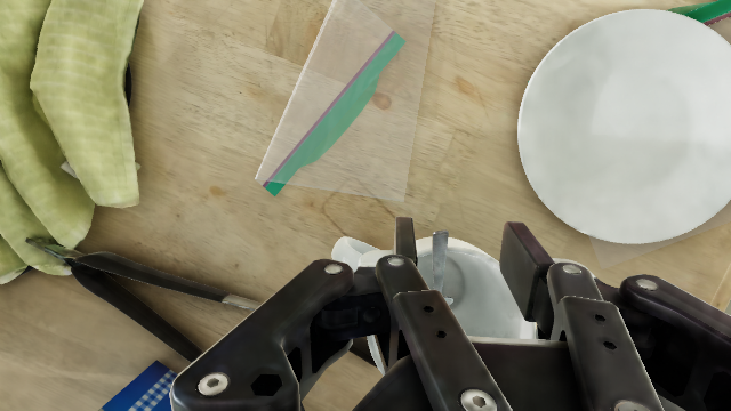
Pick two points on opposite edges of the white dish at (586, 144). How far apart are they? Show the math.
Real size ≈ 17.1 cm
Edges: (624, 11), (624, 243)
Size in pixels = 243 - 11 = 232 px
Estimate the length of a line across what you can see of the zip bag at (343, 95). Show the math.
Real size ≈ 10.1 cm
Edges: (294, 88), (418, 108)
Size in pixels = √((418 - 294)² + (108 - 88)²) = 126 px
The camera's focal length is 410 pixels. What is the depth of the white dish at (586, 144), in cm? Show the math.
Distance = focal length × real size / size in pixels = 410 × 17.1 / 232 = 30.2 cm
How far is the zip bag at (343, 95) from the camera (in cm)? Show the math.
Distance = focal length × real size / size in pixels = 410 × 10.1 / 126 = 32.9 cm
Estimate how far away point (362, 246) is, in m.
0.311
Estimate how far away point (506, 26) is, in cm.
32.6
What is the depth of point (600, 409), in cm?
7.0
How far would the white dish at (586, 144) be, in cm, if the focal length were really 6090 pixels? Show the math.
Distance = focal length × real size / size in pixels = 6090 × 17.1 / 232 = 448.9 cm
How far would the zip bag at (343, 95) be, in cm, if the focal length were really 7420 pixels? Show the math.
Distance = focal length × real size / size in pixels = 7420 × 10.1 / 126 = 594.8 cm
